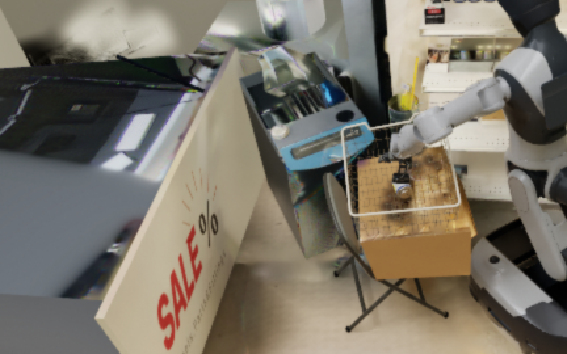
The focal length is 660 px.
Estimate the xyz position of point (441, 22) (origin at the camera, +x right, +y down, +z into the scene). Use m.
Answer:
(0.716, -0.698, 3.018)

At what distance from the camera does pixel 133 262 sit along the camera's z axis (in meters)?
2.746

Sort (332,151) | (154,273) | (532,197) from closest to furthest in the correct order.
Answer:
(532,197) < (154,273) < (332,151)

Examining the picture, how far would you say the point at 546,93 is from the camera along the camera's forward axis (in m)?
2.301

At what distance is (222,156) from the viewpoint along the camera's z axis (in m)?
3.607

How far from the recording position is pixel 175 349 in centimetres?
308.3

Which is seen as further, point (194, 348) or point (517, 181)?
point (194, 348)

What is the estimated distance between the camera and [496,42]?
130.22 inches

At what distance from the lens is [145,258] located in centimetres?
283.6

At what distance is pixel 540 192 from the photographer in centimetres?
267.0

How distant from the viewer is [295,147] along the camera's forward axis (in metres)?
3.129

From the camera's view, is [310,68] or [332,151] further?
[310,68]

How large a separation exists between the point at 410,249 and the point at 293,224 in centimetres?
100.6

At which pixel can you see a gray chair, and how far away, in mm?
(336, 211), 2826 mm

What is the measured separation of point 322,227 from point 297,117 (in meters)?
0.621

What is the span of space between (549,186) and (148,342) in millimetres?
1782

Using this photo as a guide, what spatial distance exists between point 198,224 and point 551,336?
1.696m

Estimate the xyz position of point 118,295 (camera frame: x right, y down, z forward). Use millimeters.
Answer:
(-661, 477, 2643)
